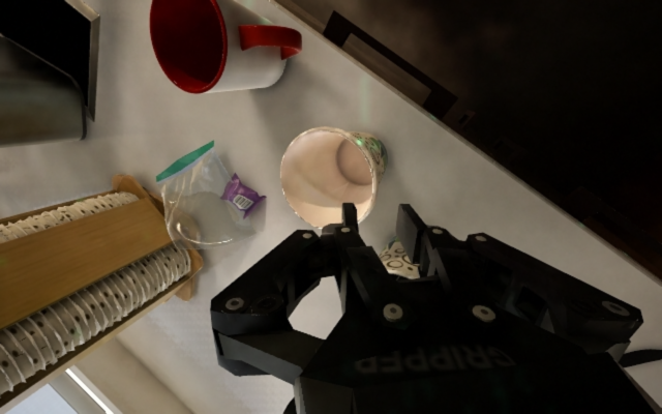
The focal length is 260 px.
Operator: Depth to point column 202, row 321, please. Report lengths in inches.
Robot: That's 23.2 inches.
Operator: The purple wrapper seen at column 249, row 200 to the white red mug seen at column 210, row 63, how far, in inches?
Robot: Approximately 7.2 inches.
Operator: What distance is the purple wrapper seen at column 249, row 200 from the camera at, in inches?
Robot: It's about 15.6 inches away.
